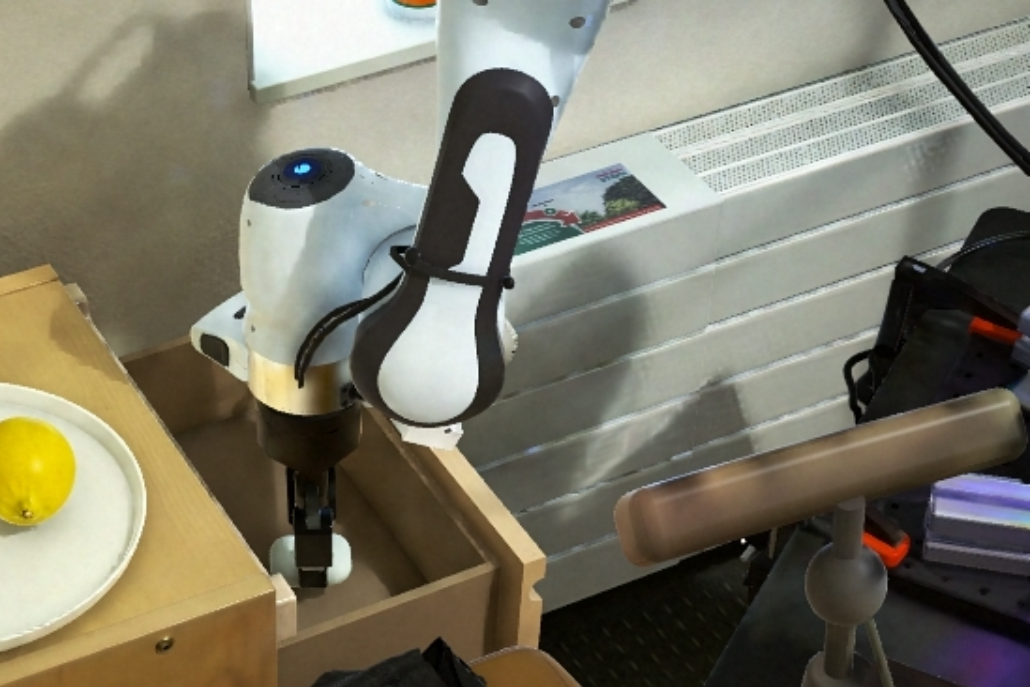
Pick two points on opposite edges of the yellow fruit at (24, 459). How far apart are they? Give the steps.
Physical size ≈ 7.2 cm
Endpoints: (24, 416), (24, 525)
Size in the image = 525 - 416 = 109 px
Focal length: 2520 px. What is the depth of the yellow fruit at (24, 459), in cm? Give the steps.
Depth = focal length · physical size / size in the image = 2520 · 7.2 / 109 = 166.5 cm
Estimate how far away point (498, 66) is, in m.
1.500
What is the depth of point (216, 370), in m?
2.006
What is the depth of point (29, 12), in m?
1.893
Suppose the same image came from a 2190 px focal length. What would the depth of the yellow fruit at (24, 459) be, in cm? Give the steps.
Depth = focal length · physical size / size in the image = 2190 · 7.2 / 109 = 144.7 cm
